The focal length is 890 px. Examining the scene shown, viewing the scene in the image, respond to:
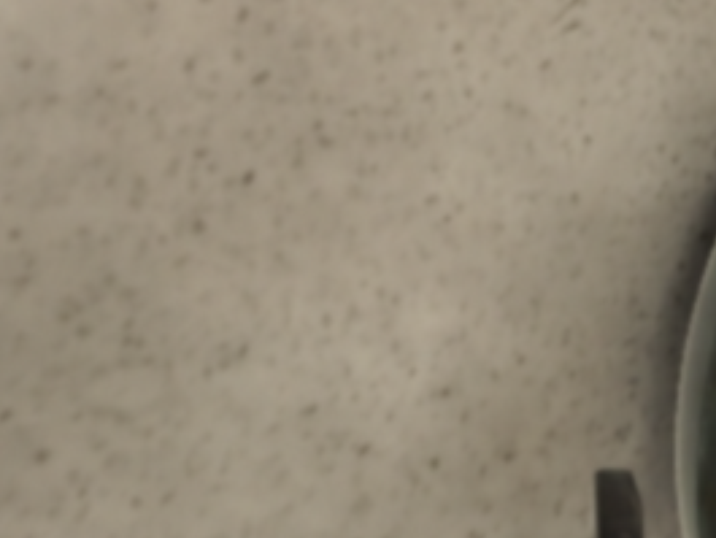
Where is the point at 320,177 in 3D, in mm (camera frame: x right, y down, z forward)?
(-7, -19, 191)

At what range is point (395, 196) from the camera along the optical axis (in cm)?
19.4

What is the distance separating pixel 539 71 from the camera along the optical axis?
197 millimetres

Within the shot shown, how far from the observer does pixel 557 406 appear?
0.693ft

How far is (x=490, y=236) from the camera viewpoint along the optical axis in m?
0.200

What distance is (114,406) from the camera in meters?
0.189

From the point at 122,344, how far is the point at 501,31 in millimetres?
101

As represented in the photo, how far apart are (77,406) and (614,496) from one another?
4.18 inches

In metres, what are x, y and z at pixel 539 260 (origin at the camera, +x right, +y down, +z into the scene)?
(0.042, -0.002, 0.204)

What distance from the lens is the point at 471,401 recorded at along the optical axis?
0.676ft

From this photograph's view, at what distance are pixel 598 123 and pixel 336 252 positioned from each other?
0.220 feet

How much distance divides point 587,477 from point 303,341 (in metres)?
0.080

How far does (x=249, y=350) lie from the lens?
0.193m

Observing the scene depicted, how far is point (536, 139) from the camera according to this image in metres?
0.199

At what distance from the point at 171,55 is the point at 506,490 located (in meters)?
0.120

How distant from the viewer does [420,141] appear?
19.4 centimetres

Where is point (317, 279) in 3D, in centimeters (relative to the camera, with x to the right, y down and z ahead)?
(-0.8, 0.2, 19.4)

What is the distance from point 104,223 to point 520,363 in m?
0.093
